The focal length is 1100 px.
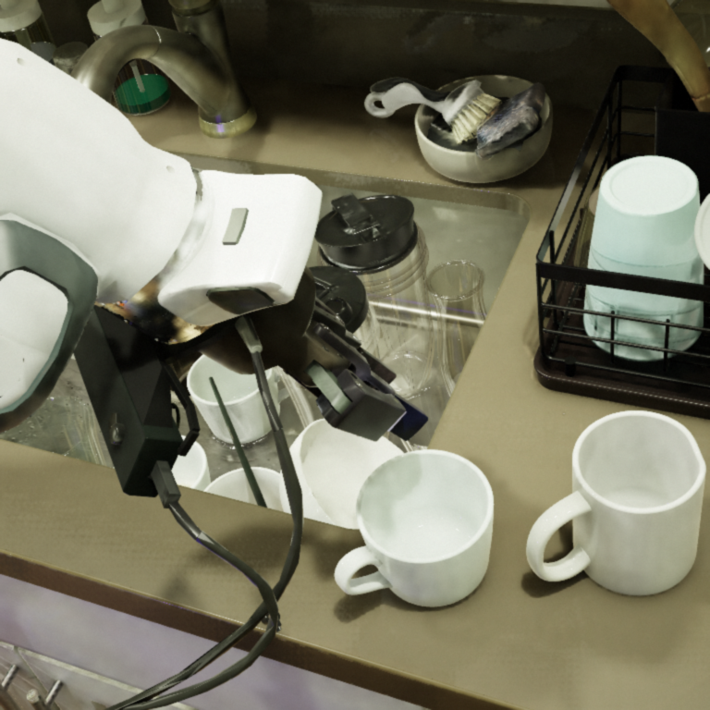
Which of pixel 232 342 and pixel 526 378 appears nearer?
pixel 232 342

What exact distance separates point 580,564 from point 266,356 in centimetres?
26.8

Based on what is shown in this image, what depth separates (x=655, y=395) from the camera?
0.808 meters

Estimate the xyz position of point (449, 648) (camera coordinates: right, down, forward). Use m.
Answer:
(0.062, 0.191, 0.712)

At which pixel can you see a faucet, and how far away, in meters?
(219, 87), 1.119 meters

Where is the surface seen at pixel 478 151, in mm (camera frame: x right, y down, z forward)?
(112, -184, 992)

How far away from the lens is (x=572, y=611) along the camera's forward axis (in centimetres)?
71.7

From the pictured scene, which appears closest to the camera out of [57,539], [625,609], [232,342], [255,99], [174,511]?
[174,511]

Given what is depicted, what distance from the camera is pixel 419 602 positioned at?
2.385ft

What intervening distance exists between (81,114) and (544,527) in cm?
37.1

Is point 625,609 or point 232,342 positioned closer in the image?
point 232,342

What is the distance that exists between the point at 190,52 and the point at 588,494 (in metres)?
0.622

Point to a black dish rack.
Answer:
(612,380)

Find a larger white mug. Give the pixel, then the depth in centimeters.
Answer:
(654,540), 67.0 centimeters

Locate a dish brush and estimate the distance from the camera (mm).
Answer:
(466, 118), 1041 mm

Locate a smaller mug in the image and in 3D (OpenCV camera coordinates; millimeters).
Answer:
(434, 553), at (55, 137, 757)

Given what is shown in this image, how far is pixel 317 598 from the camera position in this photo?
2.472ft

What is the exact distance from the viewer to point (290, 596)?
75.8 cm

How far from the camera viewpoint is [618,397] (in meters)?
0.826

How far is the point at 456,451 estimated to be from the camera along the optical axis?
2.703 ft

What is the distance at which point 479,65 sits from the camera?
1.113 metres

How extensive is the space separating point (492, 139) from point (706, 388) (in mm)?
310
